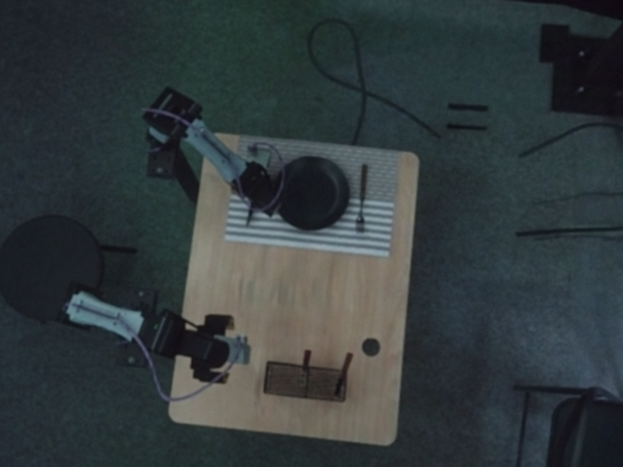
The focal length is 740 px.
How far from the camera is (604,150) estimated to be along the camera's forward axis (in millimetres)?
2701

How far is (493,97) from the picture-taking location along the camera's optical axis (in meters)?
2.743

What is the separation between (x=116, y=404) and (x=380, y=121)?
54.10 inches

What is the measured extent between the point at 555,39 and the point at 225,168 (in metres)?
1.649

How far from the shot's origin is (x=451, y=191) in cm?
266.8

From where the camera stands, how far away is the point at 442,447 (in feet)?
8.143

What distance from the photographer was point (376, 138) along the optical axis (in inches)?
106.66

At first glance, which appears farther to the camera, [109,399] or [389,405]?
[109,399]

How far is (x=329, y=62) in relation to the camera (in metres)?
2.771

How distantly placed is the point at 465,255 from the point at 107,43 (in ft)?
5.071

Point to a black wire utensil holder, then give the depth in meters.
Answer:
(345, 387), 1.810 meters

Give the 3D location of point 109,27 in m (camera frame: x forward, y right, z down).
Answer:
(2.800, -0.764, -0.781)

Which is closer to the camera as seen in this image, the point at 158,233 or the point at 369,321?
the point at 369,321

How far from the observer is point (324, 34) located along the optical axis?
2.795 meters

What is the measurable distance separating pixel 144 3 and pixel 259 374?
160.6 centimetres

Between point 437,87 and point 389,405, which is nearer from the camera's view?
point 389,405

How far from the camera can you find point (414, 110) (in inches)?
107.55

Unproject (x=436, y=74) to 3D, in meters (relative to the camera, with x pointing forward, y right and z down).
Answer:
(2.762, 0.465, -0.592)

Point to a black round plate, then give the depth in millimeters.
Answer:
[318,196], 2030 millimeters
